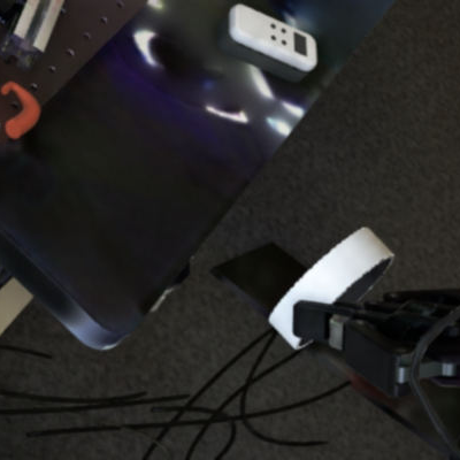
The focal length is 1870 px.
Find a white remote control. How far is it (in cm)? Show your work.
Location: (267, 39)
Edge pixels: (217, 21), (315, 65)
Apparent size = sqrt((315 - 217)^2 + (65 - 21)^2) = 107 px
Real size ≈ 8.4 cm
Distance = focal length * real size / apparent size = 1870 * 8.4 / 107 = 146.8 cm
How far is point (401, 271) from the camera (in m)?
2.617
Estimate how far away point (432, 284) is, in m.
2.644
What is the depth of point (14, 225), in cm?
123.4
